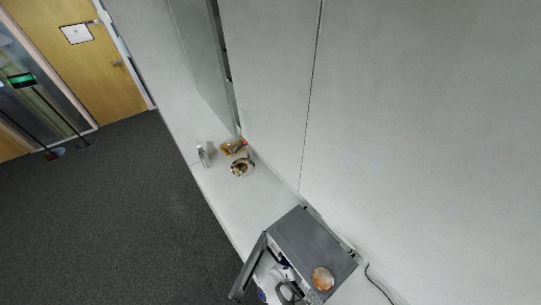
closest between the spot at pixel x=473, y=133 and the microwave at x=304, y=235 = spot at pixel x=473, y=133
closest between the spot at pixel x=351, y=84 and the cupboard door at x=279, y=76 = spot at pixel x=351, y=84
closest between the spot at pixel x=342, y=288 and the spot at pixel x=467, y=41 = spot at pixel x=467, y=41
